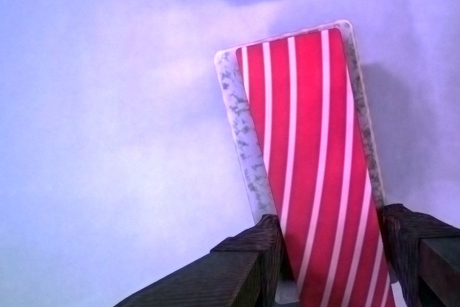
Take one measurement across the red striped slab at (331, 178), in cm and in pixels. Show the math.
Actual size ≈ 2.4 cm
Edges: (271, 191), (368, 171)
Size in pixels = √((368 - 271)² + (191 - 171)²) = 99 px
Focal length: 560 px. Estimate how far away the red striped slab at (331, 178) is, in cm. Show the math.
Depth = focal length · actual size / size in pixels = 560 · 2.4 / 99 = 13.6 cm
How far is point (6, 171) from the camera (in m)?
0.20
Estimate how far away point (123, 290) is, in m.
0.21
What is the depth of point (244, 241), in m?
0.13
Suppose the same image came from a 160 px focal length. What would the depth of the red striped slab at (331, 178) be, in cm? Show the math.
Depth = focal length · actual size / size in pixels = 160 · 2.4 / 99 = 3.9 cm
